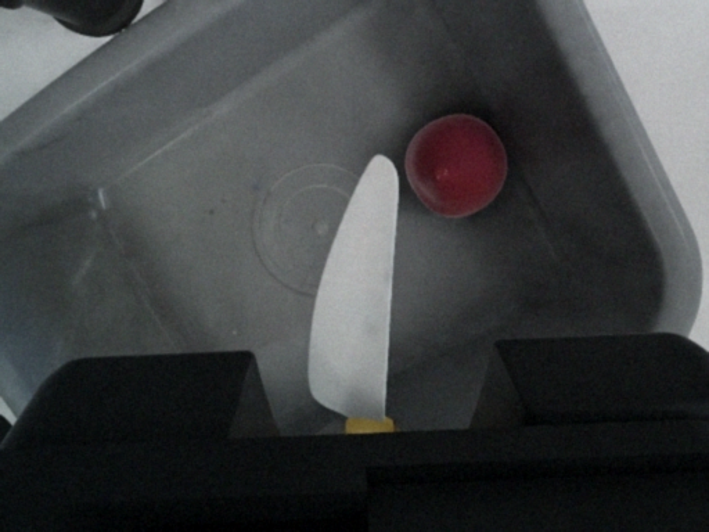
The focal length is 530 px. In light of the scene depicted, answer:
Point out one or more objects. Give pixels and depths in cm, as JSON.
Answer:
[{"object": "dark red toy", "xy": [456, 178], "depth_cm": 19.1}, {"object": "knife", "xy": [353, 316], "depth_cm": 15.5}]

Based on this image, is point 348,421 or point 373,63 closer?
point 348,421

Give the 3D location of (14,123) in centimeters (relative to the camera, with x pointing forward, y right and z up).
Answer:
(18.0, -11.5, 4.8)

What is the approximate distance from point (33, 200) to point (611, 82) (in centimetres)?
22.3

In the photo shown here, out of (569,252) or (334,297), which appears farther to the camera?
(569,252)

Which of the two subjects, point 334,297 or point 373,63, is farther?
point 373,63

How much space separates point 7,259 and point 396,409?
172 millimetres

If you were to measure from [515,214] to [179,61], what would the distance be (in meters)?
0.147

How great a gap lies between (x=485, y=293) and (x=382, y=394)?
102mm

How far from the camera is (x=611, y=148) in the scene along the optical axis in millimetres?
157

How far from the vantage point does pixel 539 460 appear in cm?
3.8

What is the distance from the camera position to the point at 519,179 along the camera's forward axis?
22.7cm

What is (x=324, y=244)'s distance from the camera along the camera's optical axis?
0.806 ft

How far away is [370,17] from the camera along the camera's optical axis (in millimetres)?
222

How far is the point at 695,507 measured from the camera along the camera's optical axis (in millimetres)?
36

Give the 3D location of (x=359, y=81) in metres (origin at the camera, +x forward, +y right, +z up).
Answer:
(0.228, 0.002, 0.079)

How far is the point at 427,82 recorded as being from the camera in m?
0.224

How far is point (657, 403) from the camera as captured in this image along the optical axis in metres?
0.043
